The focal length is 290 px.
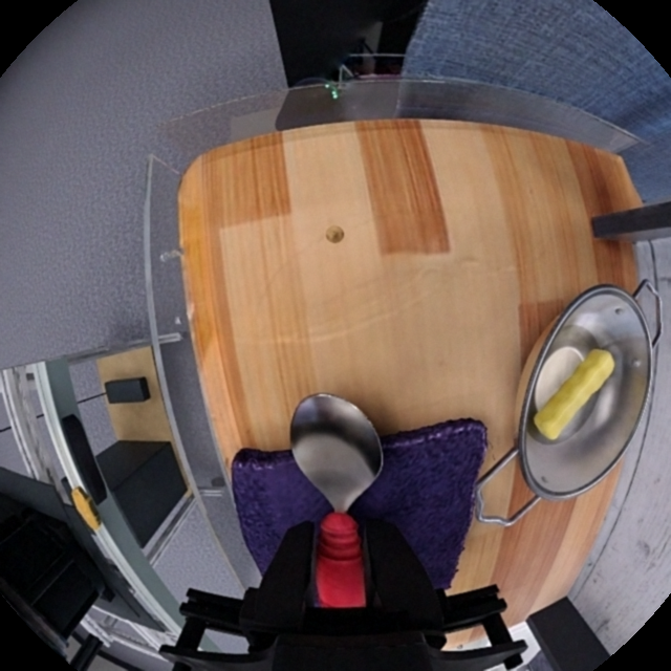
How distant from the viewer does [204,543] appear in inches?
31.04

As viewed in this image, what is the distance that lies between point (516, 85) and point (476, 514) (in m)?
0.20

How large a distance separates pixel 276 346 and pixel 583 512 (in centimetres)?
23.2

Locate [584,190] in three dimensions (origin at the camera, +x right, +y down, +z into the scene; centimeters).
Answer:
(13.7, -8.0, 10.4)

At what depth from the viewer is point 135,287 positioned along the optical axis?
0.70 metres

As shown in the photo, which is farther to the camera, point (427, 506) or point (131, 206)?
point (131, 206)

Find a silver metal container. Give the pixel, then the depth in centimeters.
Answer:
[589,439], 10.6 centimeters

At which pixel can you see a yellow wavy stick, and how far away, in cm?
(589, 382), 9.9 cm

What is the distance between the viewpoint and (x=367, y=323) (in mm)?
112

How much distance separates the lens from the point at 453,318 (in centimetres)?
11.1

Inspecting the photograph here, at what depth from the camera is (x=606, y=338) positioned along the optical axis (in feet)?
0.34

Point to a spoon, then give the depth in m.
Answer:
(326, 441), 0.096 m

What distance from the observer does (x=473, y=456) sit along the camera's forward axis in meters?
0.11

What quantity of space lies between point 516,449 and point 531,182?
0.12 metres

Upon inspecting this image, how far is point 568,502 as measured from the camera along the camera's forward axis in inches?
4.85

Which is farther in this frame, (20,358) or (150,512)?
(20,358)

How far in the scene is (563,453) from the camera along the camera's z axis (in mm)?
109

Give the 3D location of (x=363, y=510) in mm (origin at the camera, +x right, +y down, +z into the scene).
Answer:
(12, 74, 108)

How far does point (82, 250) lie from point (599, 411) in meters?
1.19

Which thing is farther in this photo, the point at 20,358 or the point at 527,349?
the point at 20,358
